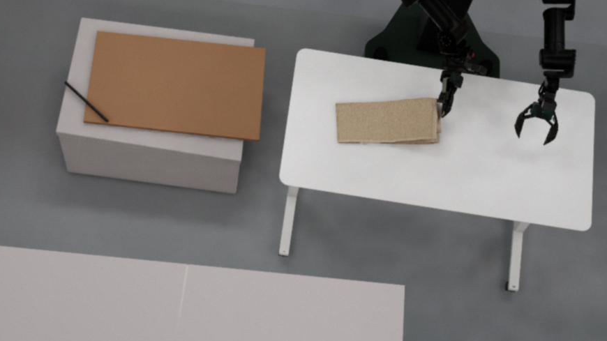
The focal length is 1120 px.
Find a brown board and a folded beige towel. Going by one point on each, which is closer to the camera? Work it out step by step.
Brown board: at (144, 65), depth ~ 478.6 cm
Folded beige towel: at (360, 120), depth ~ 432.0 cm
Compare the depths: 432.0 < 478.6
Closer: folded beige towel
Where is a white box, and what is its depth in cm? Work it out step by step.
Pixel: (155, 160)
Edges: (57, 125), (237, 181)
Size in the image = sqrt((237 - 57)**2 + (181 - 125)**2) = 189 px
Physical size ~ 81.0 cm
Depth = focal length * physical size / size in the image = 1120 * 81.0 / 189 = 480.0 cm
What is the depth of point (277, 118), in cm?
520.0
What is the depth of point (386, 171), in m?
4.266
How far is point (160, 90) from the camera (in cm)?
475.2
